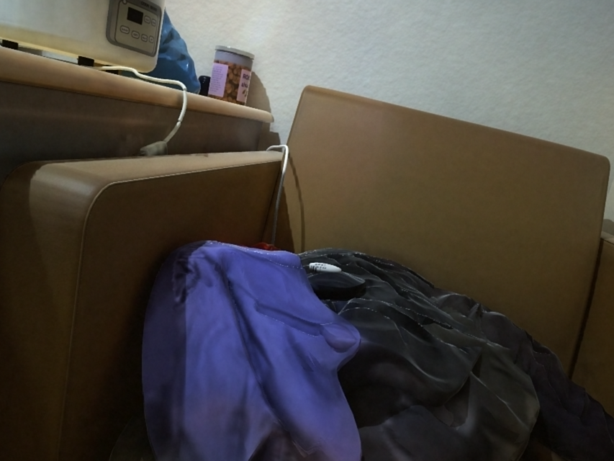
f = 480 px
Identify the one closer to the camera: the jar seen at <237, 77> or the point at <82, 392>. It looks like the point at <82, 392> is nearer.
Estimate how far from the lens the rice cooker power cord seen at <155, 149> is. About 56.7 cm.
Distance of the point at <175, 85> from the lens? The depth is 101.5 cm.
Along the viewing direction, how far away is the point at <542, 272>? Looks like 81.1 cm.
